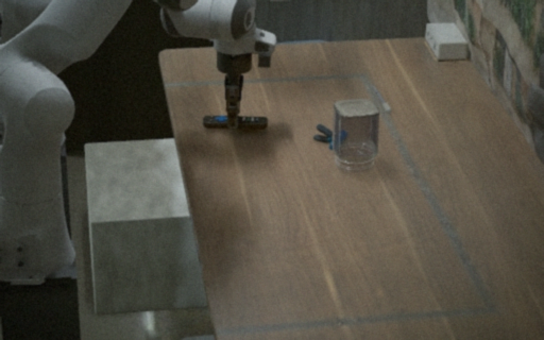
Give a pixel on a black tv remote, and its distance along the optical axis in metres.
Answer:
(251, 124), 3.223 metres

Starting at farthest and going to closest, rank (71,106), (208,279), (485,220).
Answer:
1. (485,220)
2. (208,279)
3. (71,106)

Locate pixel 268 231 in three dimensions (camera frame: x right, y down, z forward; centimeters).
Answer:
(-0.7, 11.6, 284.3)

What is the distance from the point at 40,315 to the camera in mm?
2709

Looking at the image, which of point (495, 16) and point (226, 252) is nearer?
point (226, 252)

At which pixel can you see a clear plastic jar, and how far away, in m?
(363, 138), 3.023 m

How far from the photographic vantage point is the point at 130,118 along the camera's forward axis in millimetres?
5034

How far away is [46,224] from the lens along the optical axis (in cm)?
264.9

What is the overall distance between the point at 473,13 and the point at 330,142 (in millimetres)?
538

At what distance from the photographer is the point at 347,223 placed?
113.02 inches

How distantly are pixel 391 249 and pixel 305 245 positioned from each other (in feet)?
0.524

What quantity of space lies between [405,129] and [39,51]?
96.7 cm

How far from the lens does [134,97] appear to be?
5000mm

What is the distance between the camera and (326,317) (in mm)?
2575

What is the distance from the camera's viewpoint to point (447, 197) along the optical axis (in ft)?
9.744

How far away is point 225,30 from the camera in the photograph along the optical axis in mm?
3000

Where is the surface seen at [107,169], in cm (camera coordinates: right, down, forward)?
(-47.3, -0.2, 432.6)

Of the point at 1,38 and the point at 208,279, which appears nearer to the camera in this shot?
the point at 208,279

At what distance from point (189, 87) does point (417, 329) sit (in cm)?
110.0

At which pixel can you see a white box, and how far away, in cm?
(444, 35), 361.5 cm
